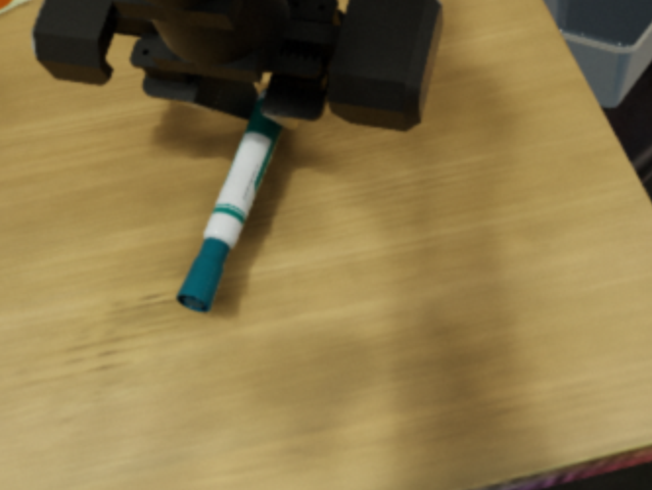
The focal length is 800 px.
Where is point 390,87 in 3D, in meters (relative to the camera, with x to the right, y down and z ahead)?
(0.027, -0.066, 0.332)

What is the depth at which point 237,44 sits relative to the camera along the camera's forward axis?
1.089 feet

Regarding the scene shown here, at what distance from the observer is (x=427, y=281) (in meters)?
0.40

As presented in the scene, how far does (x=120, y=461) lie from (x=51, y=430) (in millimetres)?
39

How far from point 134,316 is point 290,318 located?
80 millimetres

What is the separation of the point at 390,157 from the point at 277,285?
0.325 feet

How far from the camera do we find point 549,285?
0.39 meters

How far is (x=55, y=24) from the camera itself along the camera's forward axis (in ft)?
1.21

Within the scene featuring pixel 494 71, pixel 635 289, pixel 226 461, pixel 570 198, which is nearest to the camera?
pixel 226 461

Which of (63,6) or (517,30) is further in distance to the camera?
(517,30)

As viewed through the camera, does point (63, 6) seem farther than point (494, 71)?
No

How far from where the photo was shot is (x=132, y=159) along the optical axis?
1.512ft

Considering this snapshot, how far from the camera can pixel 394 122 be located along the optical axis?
34.6 centimetres

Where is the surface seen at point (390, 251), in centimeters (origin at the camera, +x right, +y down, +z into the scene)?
(3.3, 0.4, 41.0)

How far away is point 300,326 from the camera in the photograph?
0.39 metres

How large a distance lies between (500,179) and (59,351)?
9.62 inches

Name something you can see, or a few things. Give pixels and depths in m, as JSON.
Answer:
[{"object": "marker", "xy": [232, 208], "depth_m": 0.399}]

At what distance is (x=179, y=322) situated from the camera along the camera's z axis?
15.76 inches
